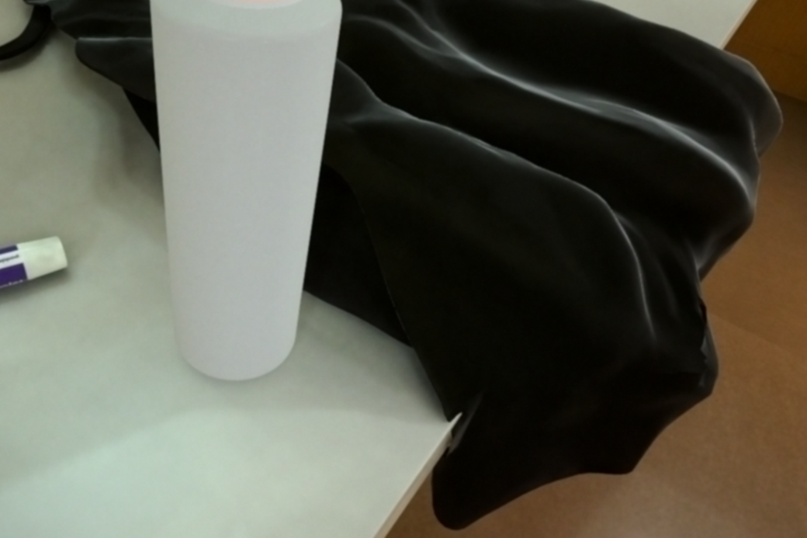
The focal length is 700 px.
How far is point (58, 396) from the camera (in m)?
0.28
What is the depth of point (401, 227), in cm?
27.5
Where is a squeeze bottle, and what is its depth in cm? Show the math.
Location: (222, 181)
Opposite edges: (163, 177), (318, 180)
Apparent size = sqrt((318 - 163)^2 + (180 - 177)^2) = 155 px
Actual size: about 5.1 cm
Depth = focal length * actual size / apparent size = 700 * 5.1 / 155 = 23.0 cm
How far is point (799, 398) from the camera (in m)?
1.32
